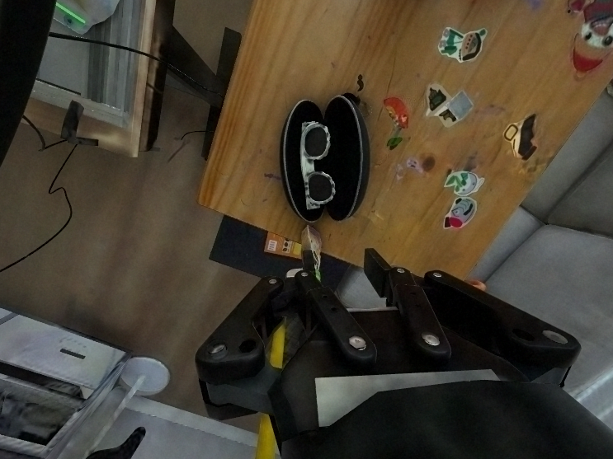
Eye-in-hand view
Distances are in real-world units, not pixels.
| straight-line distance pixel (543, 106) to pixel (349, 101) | 316 millimeters |
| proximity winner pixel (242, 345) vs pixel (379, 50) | pixel (242, 345) |
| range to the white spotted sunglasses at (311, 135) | 293 millimeters |
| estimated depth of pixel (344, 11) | 274 millimeters |
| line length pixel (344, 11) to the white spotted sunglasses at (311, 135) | 157 millimeters |
